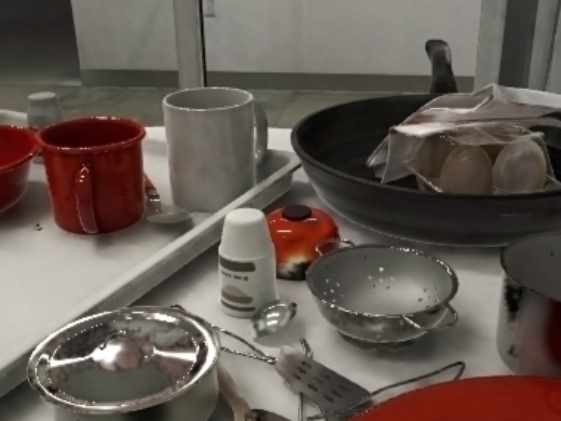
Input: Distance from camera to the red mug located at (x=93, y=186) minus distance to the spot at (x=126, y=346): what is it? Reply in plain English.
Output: Subtracting the depth of the spot at (x=126, y=346) from that of the red mug located at (x=93, y=186) gives 19.4 cm.
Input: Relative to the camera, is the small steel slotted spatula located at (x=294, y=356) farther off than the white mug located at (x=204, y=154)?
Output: No
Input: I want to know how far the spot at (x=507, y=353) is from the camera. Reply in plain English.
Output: The estimated depth of the spot at (x=507, y=353) from the camera is 42.4 cm.
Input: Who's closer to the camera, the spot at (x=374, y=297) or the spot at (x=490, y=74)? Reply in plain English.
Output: Out of the spot at (x=374, y=297) and the spot at (x=490, y=74), closest to the camera is the spot at (x=374, y=297).
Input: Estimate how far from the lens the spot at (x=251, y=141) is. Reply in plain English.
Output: Relative to the camera, the spot at (x=251, y=141) sits at a depth of 65.6 cm.
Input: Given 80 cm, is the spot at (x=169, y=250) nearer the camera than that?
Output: Yes
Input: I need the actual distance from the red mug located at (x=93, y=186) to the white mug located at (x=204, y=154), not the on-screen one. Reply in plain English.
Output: The estimated distance from the white mug located at (x=204, y=154) to the red mug located at (x=93, y=186) is 9.8 cm.
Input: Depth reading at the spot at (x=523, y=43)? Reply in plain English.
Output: Along the camera's viewing axis, the spot at (x=523, y=43) is 214.5 cm out.
